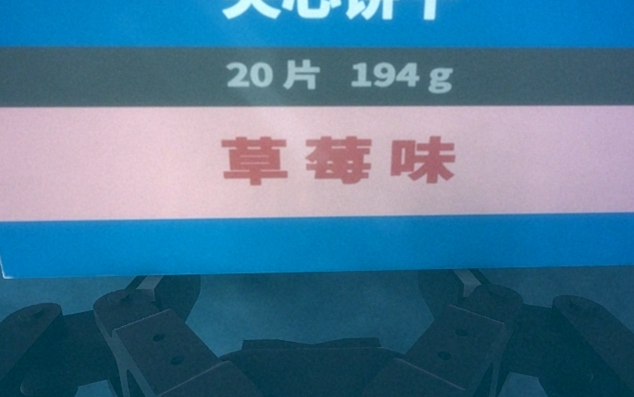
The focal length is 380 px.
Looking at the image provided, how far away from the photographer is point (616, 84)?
0.335ft

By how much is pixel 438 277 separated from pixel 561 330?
39mm

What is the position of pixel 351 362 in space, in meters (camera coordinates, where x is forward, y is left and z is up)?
(0.078, -0.007, -0.034)

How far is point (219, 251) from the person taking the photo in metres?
0.112

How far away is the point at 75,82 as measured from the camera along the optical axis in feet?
0.326

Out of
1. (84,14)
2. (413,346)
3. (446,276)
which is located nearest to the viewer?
(413,346)

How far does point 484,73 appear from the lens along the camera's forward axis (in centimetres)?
10.1

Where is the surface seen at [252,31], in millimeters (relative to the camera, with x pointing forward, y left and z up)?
(97, 16, 43)

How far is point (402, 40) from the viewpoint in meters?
0.098

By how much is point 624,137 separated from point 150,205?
0.443ft

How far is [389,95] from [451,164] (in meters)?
0.026

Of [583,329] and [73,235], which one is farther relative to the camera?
[73,235]

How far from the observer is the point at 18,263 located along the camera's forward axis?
111 millimetres

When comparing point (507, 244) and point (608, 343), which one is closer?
point (608, 343)

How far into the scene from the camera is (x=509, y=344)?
99 millimetres

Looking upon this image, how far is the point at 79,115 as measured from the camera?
3.99 inches

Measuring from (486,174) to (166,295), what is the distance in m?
0.100

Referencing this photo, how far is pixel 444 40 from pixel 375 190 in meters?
0.043

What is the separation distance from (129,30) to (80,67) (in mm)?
16

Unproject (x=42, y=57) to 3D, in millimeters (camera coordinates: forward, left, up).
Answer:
(98, 71, 36)

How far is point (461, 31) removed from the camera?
0.098 m

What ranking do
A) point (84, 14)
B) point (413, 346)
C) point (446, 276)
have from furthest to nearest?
point (446, 276)
point (84, 14)
point (413, 346)
